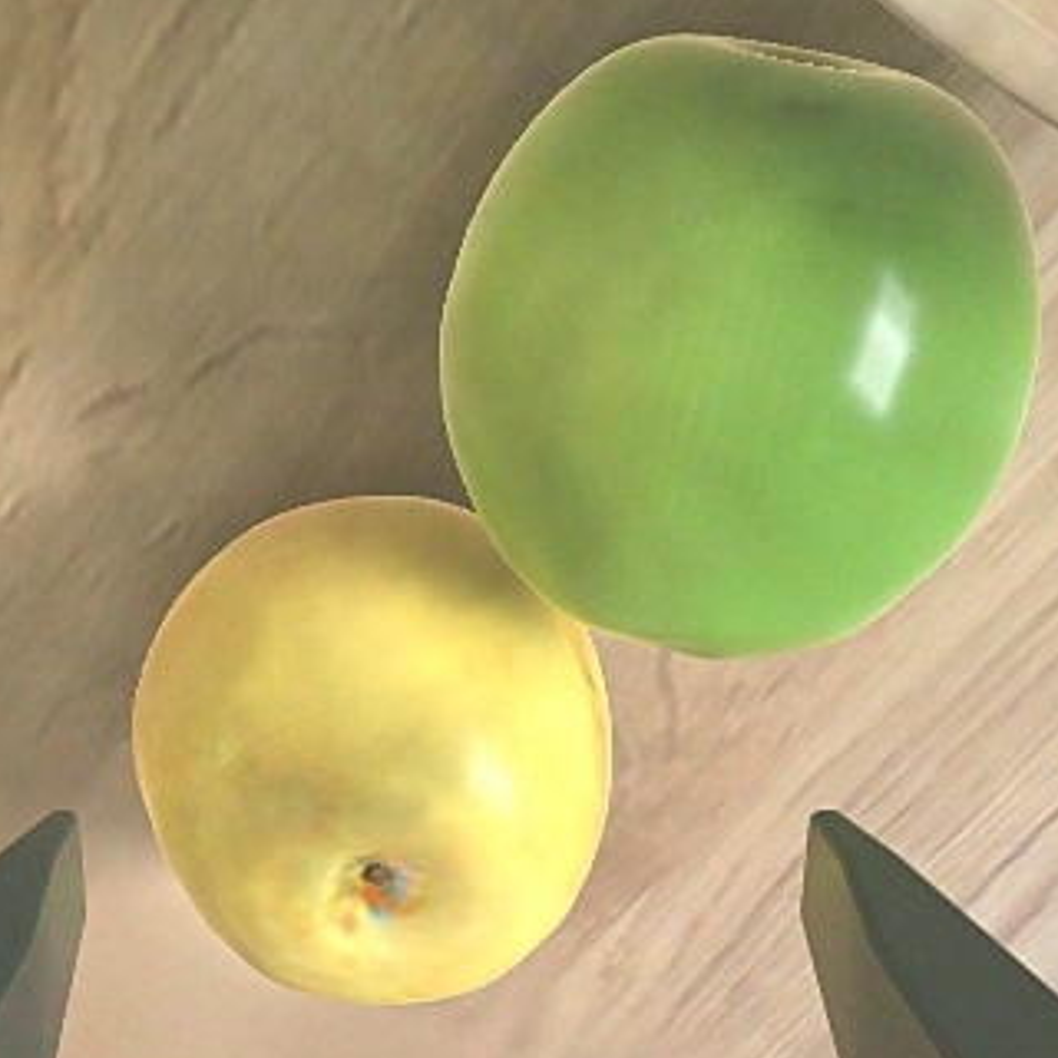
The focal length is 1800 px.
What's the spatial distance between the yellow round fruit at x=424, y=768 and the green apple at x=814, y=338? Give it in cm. 8 cm
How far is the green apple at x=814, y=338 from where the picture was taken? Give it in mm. 210 mm
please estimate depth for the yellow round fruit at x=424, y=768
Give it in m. 0.25 m
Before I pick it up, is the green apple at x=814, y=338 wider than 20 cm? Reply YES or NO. NO
